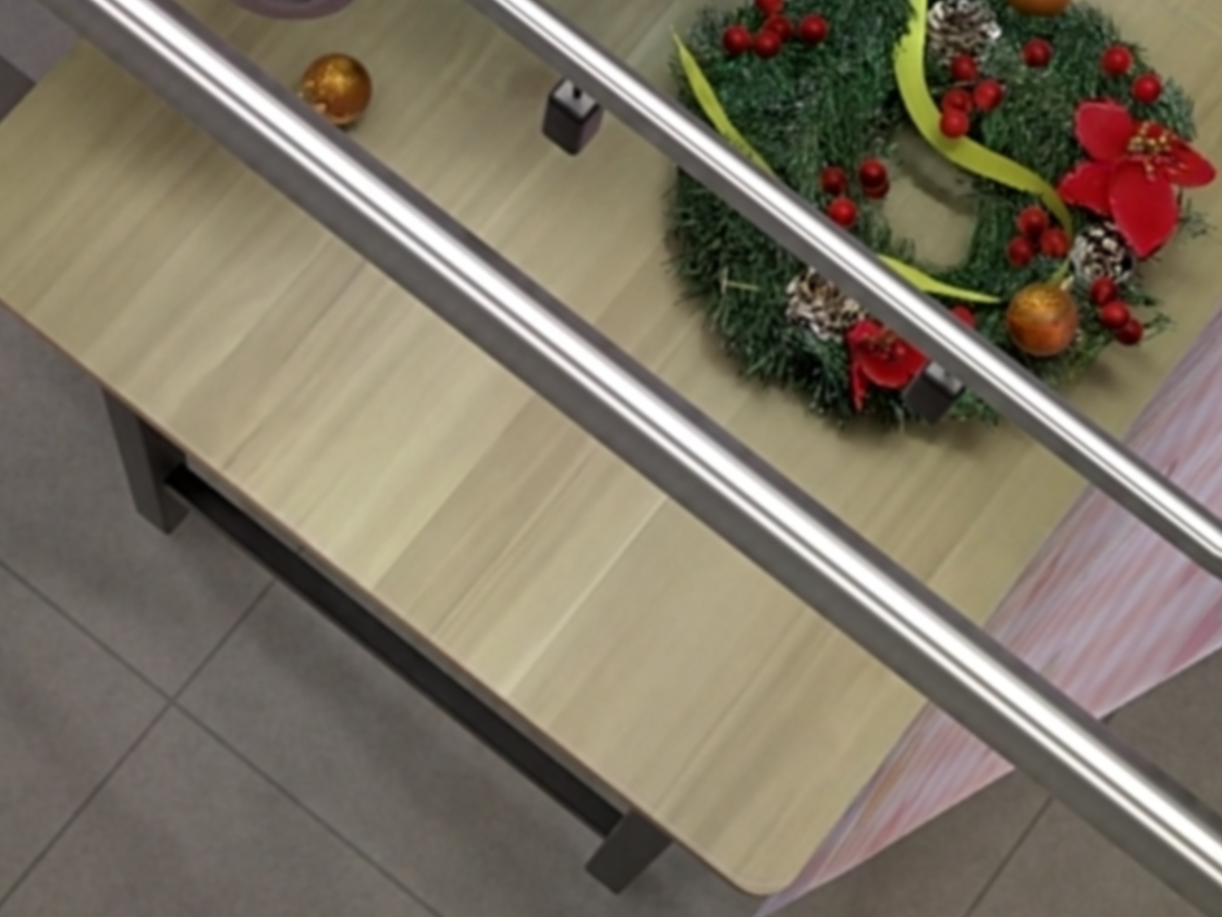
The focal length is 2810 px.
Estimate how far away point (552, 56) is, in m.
0.65
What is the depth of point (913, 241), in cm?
160.5
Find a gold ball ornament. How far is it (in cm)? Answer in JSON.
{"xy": [1046, 306], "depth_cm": 148.8}
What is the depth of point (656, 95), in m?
0.65
